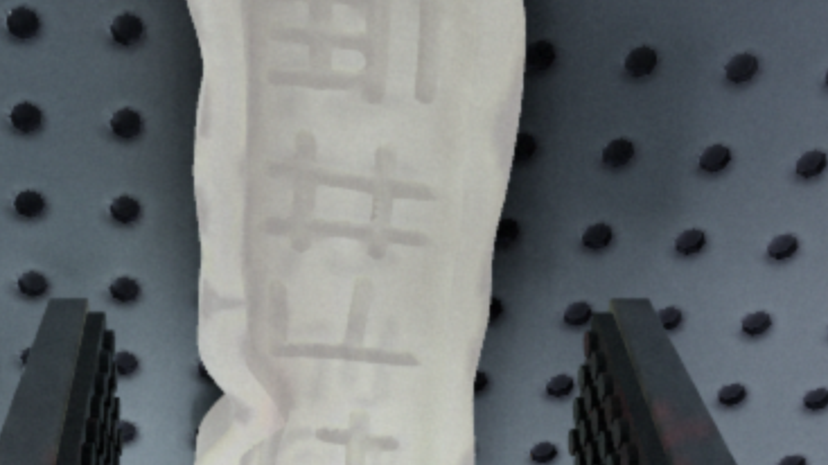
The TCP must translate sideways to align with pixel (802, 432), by 7.1 centimetres to the right.
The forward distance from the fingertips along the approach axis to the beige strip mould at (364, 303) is 2.2 centimetres.
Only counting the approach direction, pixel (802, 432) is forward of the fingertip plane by 2.9 centimetres.
